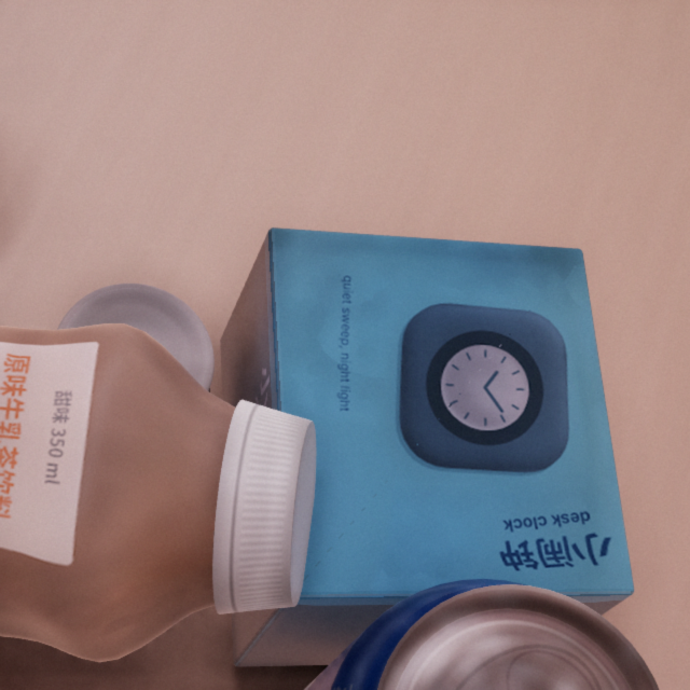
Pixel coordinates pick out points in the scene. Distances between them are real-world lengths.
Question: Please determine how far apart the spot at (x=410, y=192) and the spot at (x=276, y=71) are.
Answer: Best guess: 5.0 centimetres.

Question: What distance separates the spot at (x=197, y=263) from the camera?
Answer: It's roughly 46.3 centimetres from the lens.

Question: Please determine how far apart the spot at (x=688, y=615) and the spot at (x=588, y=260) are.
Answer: 10.0 centimetres or so.

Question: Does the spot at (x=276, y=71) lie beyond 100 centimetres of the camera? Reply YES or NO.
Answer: NO

